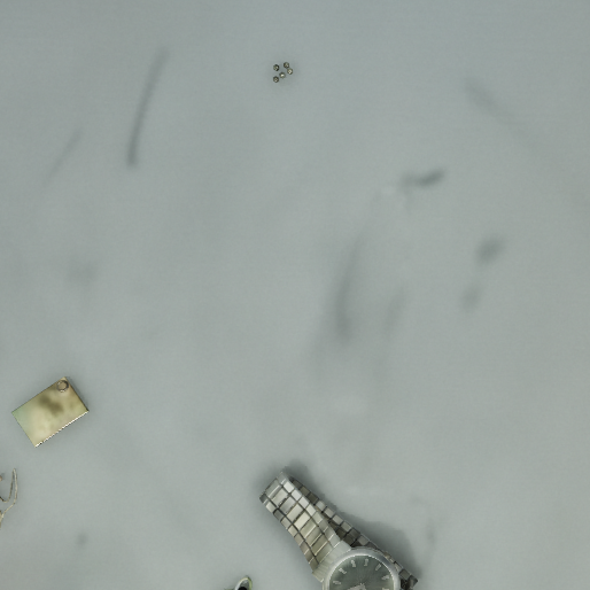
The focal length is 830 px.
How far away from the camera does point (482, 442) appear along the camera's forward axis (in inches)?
13.97

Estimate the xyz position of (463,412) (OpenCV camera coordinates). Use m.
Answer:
(0.074, 0.052, 0.358)

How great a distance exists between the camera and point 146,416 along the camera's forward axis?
388 millimetres

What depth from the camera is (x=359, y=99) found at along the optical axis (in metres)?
0.384

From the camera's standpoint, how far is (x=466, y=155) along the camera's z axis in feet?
1.216

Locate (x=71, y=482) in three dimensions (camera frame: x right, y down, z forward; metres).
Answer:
(-0.097, 0.086, 0.392)

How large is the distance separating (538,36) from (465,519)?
0.707 feet

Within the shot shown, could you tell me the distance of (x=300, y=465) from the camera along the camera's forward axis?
14.61 inches

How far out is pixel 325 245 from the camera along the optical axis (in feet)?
1.246

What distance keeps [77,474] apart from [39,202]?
122 mm

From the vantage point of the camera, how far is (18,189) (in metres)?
0.412

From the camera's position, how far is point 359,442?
14.43 inches

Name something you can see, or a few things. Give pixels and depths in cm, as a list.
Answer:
- rectangle pendant [38, 429]: 39.5 cm
